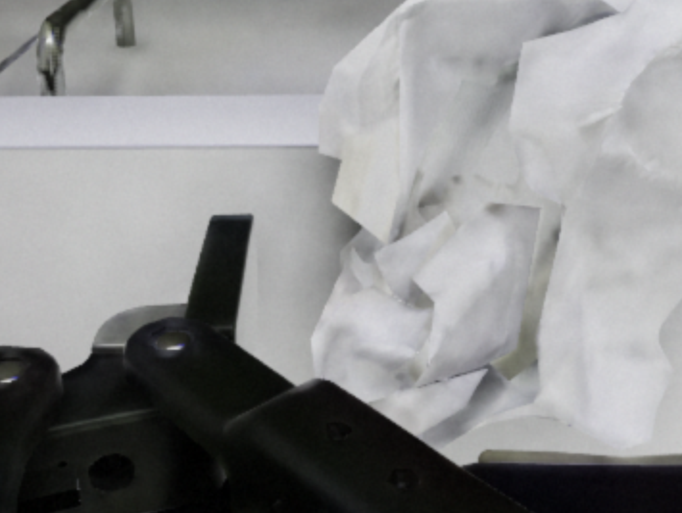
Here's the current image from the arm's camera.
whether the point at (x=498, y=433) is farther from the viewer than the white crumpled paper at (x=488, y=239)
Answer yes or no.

Yes.

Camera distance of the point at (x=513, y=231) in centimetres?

15.1

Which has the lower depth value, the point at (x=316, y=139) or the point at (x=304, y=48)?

point at (x=316, y=139)

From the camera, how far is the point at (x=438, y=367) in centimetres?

15.9

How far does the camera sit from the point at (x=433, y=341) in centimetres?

15.3

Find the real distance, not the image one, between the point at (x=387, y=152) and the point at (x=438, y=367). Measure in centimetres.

3.7

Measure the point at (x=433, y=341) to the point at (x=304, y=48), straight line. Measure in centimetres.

23.3

